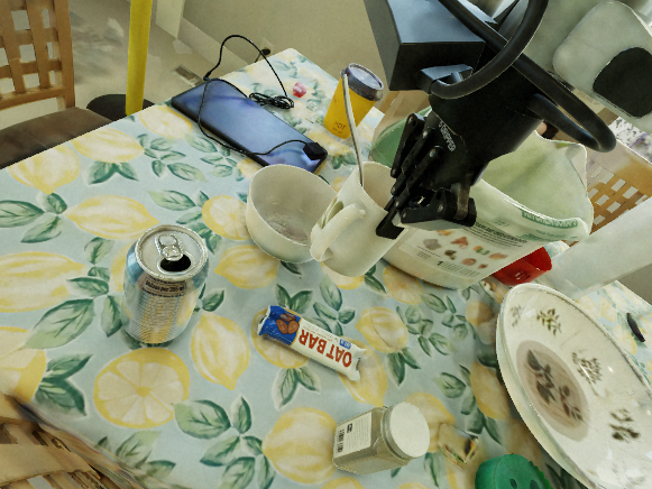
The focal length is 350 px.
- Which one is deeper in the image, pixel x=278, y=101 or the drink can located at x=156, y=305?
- Pixel x=278, y=101.
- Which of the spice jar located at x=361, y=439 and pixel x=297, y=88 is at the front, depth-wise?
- The spice jar located at x=361, y=439.
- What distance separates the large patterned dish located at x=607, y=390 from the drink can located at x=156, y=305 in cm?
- 73.0 cm.
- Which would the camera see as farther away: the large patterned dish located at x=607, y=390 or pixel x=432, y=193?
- The large patterned dish located at x=607, y=390.
